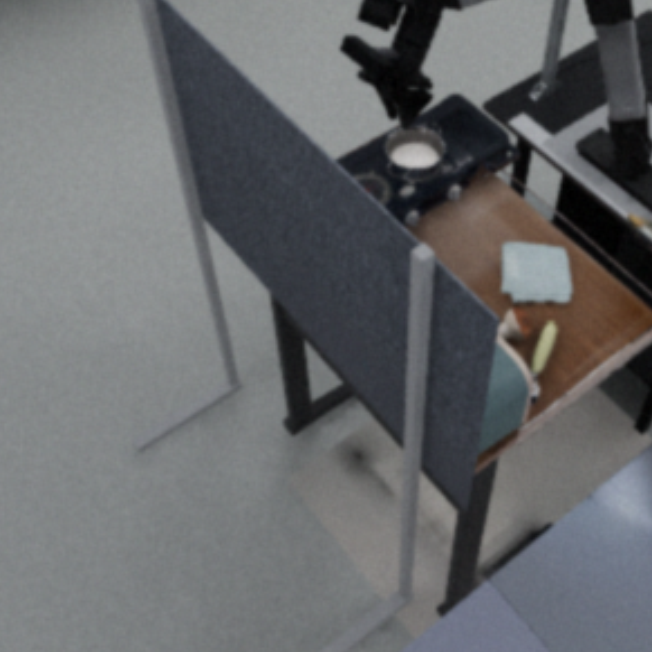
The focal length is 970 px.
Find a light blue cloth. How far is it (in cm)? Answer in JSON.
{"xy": [547, 281], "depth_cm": 153.1}
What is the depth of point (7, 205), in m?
2.492
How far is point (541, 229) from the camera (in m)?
1.611
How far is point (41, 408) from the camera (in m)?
2.130
